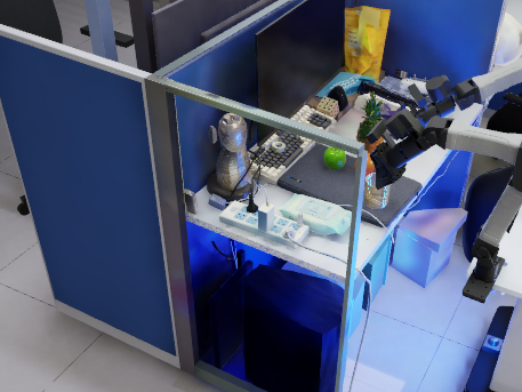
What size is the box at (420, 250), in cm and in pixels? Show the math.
Actual span: about 33.5 cm
Edge pixels: (410, 279), (437, 209)
Span in pixels = sqrt((437 - 410)^2 + (279 - 209)^2) = 75 px
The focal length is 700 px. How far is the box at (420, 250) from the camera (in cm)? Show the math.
Distance = focal length * actual span / span in pixels = 700 * 33.5 / 75 = 312.7 cm
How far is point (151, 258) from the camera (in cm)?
229.5
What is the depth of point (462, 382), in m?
2.654
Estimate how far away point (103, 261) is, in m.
2.435
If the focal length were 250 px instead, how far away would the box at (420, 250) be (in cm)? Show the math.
Distance = focal length * actual span / span in pixels = 250 * 33.5 / 75 = 111.7 cm
